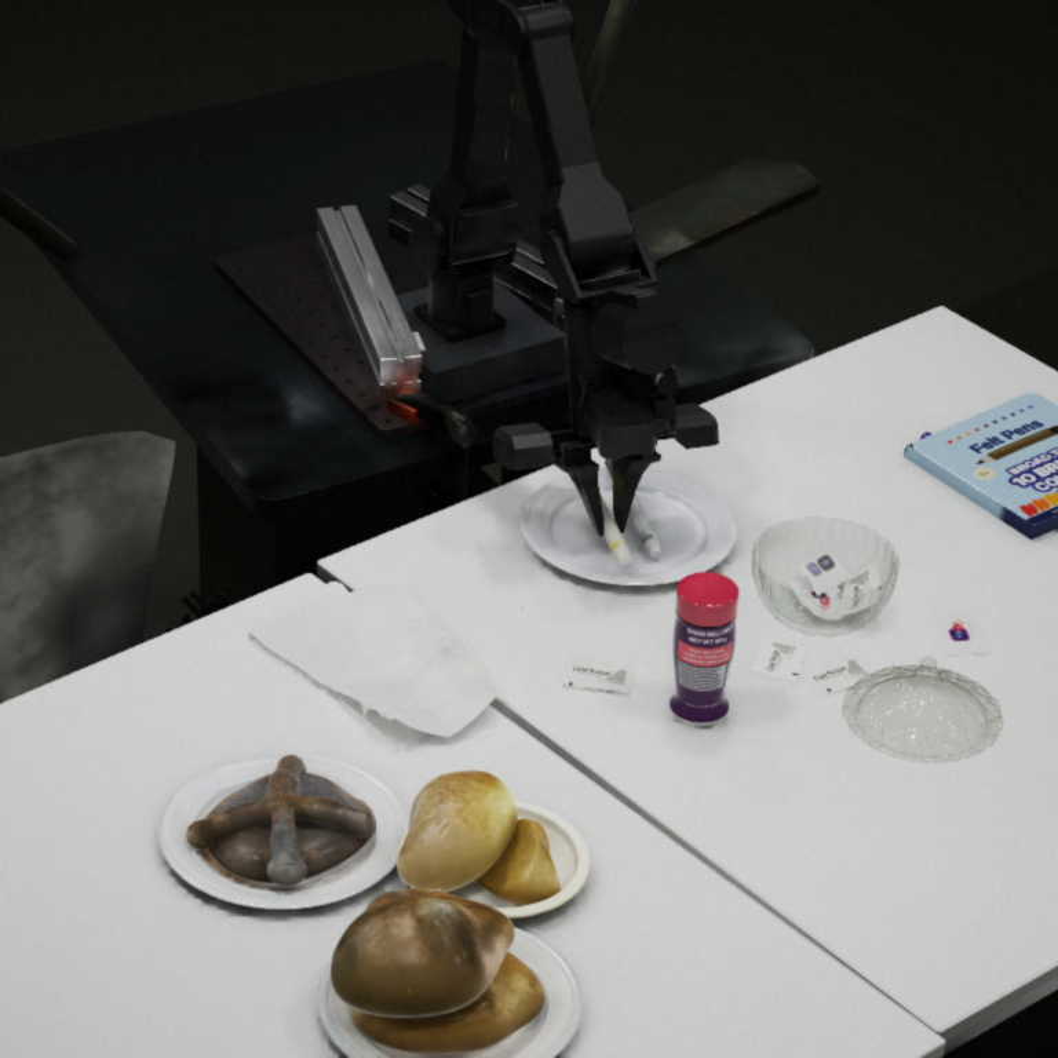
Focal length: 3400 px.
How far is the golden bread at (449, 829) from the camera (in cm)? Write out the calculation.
True span: about 7.4 cm
Opposite edges: (410, 819), (506, 845)
Apparent span = sqrt((506 - 410)^2 + (845 - 819)^2) = 99 px
Depth = focal length * true span / apparent span = 3400 * 7.4 / 99 = 254.1 cm
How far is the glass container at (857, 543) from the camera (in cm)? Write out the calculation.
True span: about 12.0 cm
Opposite edges: (752, 577), (896, 577)
Apparent span = 896 - 752 = 144 px
Depth = focal length * true span / apparent span = 3400 * 12.0 / 144 = 283.3 cm
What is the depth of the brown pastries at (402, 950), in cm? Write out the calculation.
True span: about 11.1 cm
Opposite edges: (343, 933), (493, 978)
Apparent span = sqrt((493 - 343)^2 + (978 - 933)^2) = 157 px
Depth = focal length * true span / apparent span = 3400 * 11.1 / 157 = 240.4 cm
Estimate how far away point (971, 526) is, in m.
2.997
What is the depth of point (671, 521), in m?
2.986
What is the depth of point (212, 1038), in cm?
240.9
